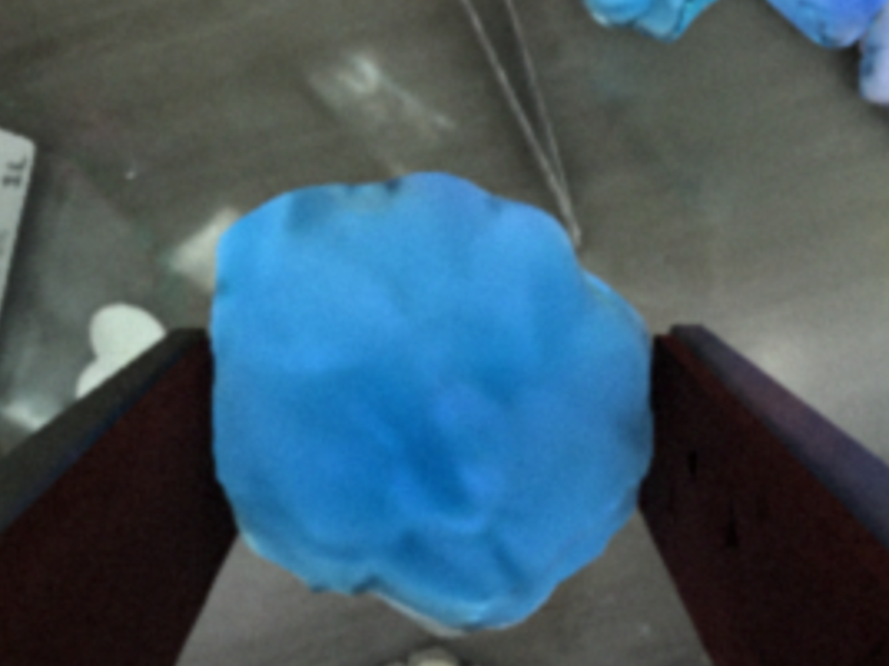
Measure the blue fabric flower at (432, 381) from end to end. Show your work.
Actual size ≈ 5.0 cm
Edge pixels: (432, 173), (432, 632)
Apparent size = 632 - 173 = 459 px
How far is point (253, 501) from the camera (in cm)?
6.8
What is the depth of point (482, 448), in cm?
6.8
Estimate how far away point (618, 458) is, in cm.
7.0
